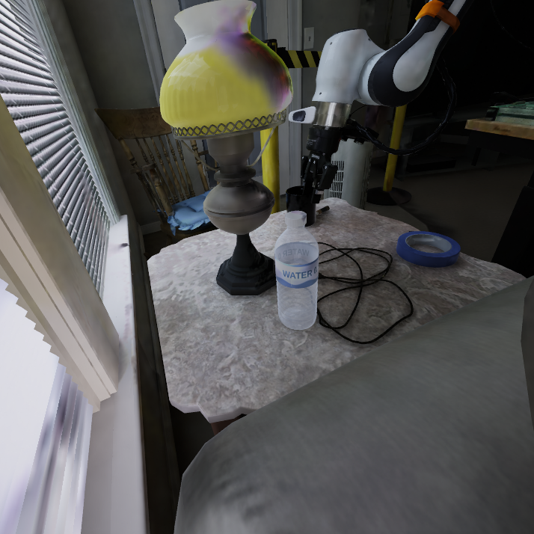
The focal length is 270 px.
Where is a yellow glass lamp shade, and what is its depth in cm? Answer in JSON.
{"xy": [215, 78], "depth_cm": 32.4}
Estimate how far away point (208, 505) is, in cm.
17.5
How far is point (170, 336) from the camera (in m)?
0.469
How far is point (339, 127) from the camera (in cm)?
61.0
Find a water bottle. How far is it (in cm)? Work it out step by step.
Position in the image: (300, 307)
Edge pixels: (275, 277), (318, 277)
Apparent span = 318 − 275 = 43 px
True span ≈ 6.2 cm
Distance = focal length × true span / apparent span = 270 × 6.2 / 43 = 38.9 cm
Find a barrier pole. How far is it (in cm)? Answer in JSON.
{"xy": [393, 197], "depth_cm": 206.2}
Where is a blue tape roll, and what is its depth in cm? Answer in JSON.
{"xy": [407, 239], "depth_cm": 59.2}
